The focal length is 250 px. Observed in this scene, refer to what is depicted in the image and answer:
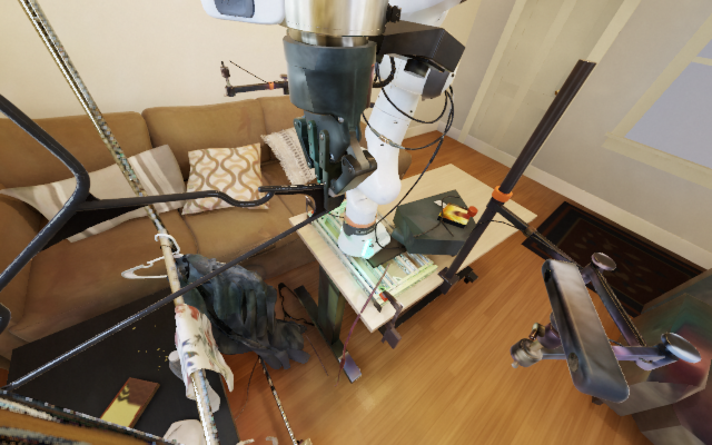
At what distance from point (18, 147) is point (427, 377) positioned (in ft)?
7.57

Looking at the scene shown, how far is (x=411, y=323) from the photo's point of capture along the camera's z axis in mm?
1617

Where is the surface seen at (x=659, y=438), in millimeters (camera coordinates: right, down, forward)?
(1412, 1008, 1169)

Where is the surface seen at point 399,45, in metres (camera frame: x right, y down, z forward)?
(0.036, -0.145, 0.206)

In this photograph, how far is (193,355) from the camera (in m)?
0.58

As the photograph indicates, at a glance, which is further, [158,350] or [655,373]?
[655,373]

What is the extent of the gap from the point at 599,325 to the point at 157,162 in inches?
72.97

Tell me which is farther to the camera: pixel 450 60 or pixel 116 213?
pixel 450 60

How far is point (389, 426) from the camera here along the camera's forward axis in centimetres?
122.1

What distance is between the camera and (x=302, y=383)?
1.31m

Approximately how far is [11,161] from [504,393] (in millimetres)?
2705

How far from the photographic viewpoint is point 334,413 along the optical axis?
1233mm

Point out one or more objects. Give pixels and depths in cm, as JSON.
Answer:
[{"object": "black clothes hanger", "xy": [76, 217], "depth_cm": 17.6}, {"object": "white floral cloth", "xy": [194, 350], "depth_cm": 58.4}, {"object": "book", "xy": [136, 404], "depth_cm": 80.7}]

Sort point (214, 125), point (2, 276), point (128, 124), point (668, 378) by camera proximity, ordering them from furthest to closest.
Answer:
point (214, 125)
point (128, 124)
point (668, 378)
point (2, 276)

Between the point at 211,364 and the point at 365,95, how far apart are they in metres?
0.71

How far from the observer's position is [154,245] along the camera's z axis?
1245mm

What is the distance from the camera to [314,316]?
4.728 feet

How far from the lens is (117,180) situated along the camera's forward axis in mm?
1304
